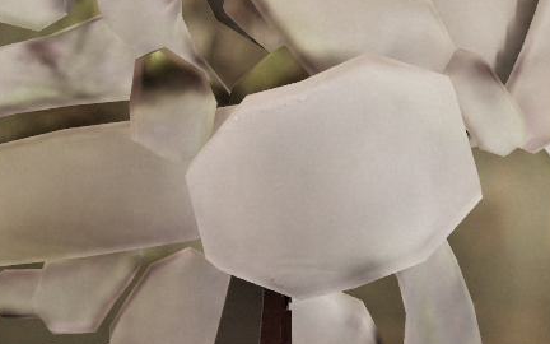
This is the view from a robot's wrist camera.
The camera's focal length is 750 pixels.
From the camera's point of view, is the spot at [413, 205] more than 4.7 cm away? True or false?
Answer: true
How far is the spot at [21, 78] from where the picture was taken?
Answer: Estimated at 10.2 cm.
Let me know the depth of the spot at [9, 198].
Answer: 8.9 cm.
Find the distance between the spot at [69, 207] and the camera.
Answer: Depth: 8.9 cm.
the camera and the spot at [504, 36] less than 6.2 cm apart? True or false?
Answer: false
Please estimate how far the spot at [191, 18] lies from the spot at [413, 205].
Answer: About 6.5 cm.
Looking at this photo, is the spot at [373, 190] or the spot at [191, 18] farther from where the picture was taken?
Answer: The spot at [191, 18] sits farther back.
